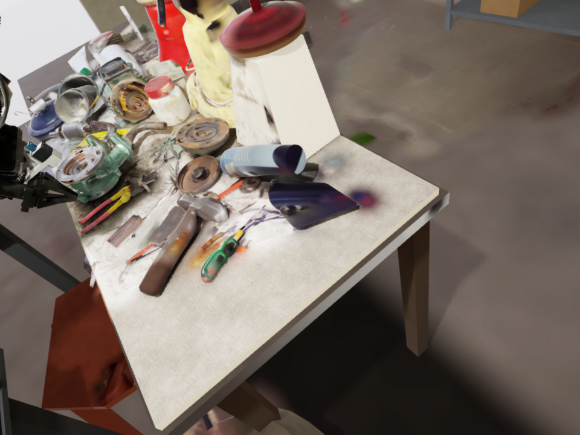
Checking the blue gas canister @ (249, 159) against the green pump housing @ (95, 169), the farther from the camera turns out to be the green pump housing.
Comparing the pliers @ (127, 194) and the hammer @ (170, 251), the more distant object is the pliers.
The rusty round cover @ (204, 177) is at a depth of 81.0 centimetres.
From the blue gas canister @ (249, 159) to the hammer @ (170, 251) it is 22.3 centimetres.
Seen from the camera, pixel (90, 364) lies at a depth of 94.4 centimetres.
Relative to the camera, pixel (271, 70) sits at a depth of 65.8 centimetres.
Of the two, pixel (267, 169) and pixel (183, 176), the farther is pixel (183, 176).
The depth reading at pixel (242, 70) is 69.8 centimetres.
